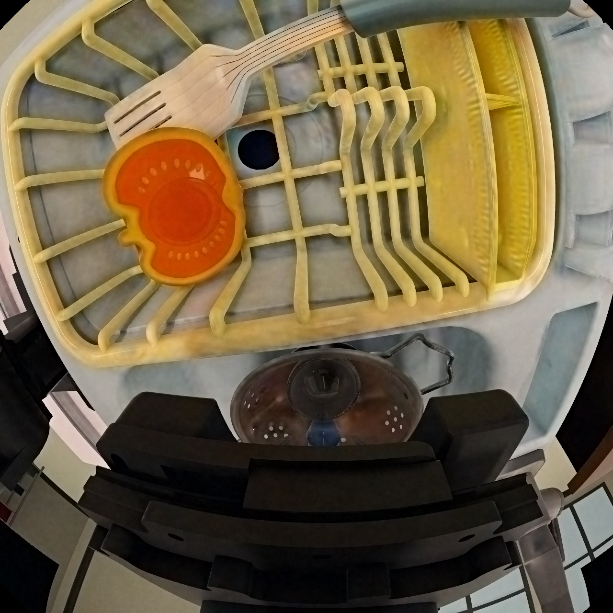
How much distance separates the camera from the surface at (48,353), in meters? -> 0.155 m
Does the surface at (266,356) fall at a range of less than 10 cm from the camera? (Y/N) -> N
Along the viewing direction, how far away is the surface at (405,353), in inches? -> 6.4 in
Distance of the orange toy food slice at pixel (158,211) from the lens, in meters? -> 0.082 m
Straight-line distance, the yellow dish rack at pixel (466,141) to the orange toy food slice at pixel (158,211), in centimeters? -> 9.8 cm
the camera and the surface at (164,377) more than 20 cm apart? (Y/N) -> N
